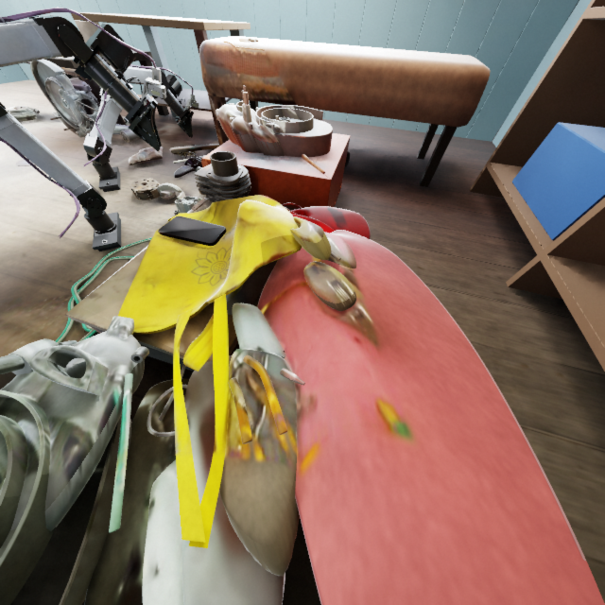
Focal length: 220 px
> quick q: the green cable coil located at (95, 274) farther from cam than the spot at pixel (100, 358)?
Yes.
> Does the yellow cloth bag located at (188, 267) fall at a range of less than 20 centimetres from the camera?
No.
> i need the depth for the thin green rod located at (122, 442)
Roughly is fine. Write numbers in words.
Twenty-seven centimetres.
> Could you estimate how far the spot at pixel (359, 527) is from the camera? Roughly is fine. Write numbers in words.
Twenty-one centimetres.
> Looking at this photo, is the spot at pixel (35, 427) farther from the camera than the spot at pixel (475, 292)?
No.
